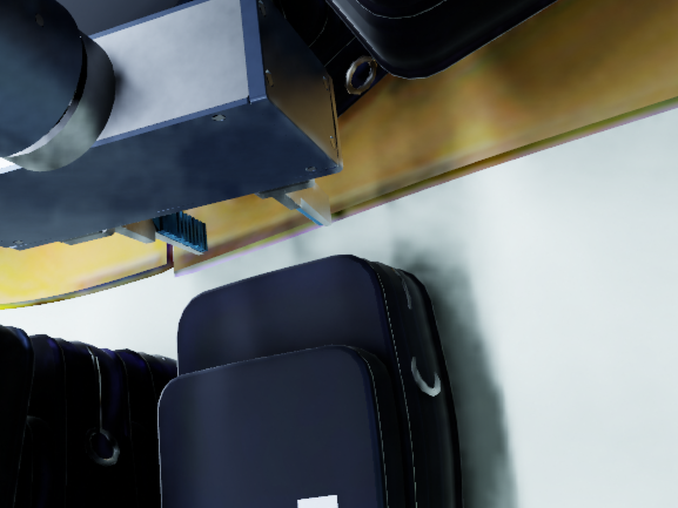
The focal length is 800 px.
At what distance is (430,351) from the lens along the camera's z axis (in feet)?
1.29

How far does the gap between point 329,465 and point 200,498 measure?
8.0 centimetres

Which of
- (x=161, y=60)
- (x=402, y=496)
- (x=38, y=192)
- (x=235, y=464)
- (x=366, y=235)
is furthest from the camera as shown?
(x=366, y=235)

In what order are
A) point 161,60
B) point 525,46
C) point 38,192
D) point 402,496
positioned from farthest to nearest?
point 525,46 > point 402,496 > point 38,192 > point 161,60

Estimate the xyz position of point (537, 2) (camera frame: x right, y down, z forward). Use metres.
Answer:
(0.091, -0.115, 0.366)

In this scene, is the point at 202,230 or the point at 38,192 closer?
the point at 38,192

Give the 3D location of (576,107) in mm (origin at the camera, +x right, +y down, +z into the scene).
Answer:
(116, -72, 393)

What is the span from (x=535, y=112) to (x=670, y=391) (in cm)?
15.1

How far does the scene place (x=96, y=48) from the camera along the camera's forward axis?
0.27 metres

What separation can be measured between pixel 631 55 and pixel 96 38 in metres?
0.25

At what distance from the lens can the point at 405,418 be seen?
35.8 centimetres

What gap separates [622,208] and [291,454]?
0.19 meters

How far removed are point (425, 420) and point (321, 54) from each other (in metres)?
0.20

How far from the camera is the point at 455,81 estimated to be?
43.5 cm

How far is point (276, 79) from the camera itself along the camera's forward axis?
0.26 m

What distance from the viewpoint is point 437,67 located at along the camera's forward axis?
14.29 inches

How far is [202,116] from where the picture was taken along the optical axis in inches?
10.05

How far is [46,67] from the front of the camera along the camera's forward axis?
23.4 centimetres

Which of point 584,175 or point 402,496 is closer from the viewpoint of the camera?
point 402,496

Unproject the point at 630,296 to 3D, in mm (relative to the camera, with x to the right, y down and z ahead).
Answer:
(132, 19, 363)

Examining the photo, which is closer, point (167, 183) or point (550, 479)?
point (167, 183)

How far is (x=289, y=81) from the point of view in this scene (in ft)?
0.89

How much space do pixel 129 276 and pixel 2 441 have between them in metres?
0.20
